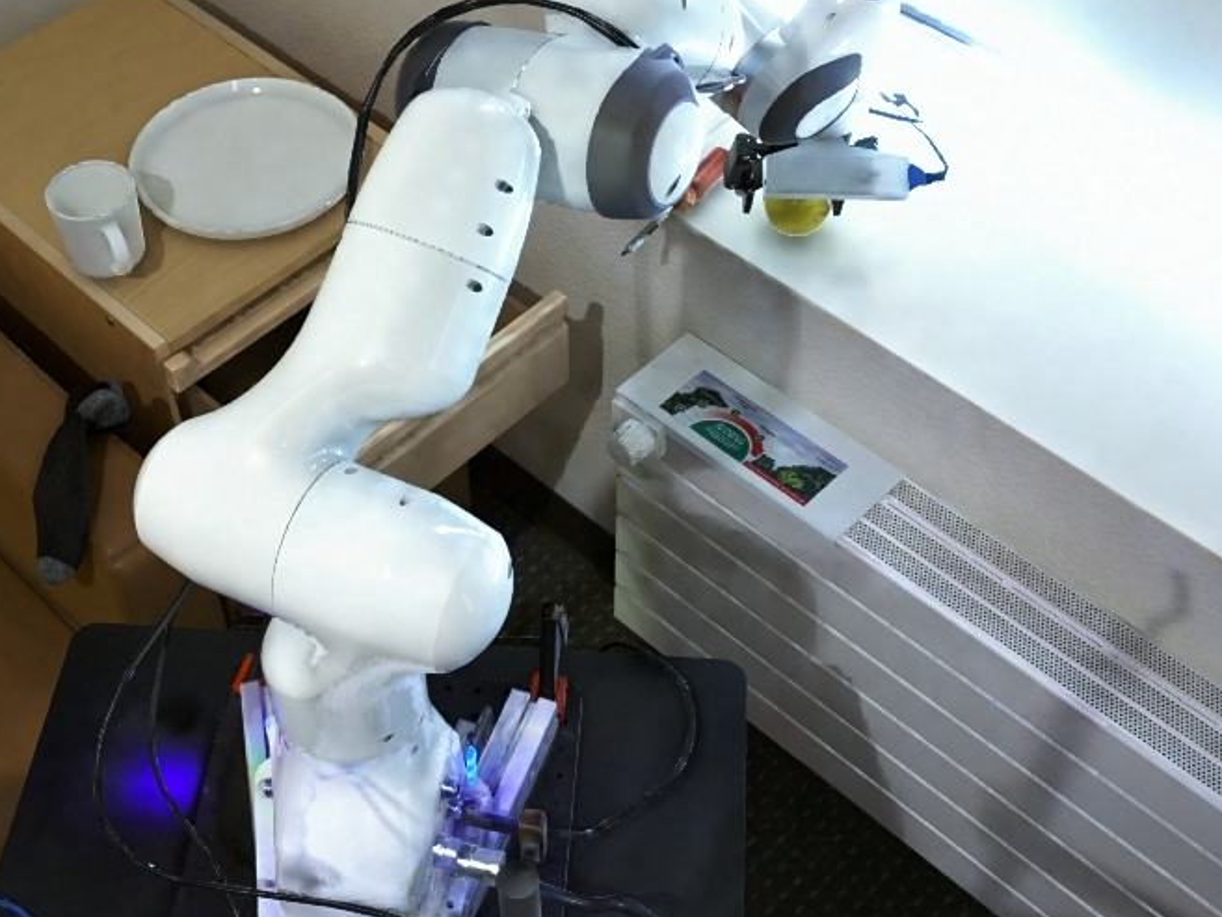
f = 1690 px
Input: Looking at the picture, what's the actual width of the white mug? In centimeters, please.
Output: 9
Input: Okay, the white plate at (246,185) versus the black sock: which one's closer to the camera?
Output: black sock
Input: how long the white mug in real life
In centimeters, please.
Output: 12
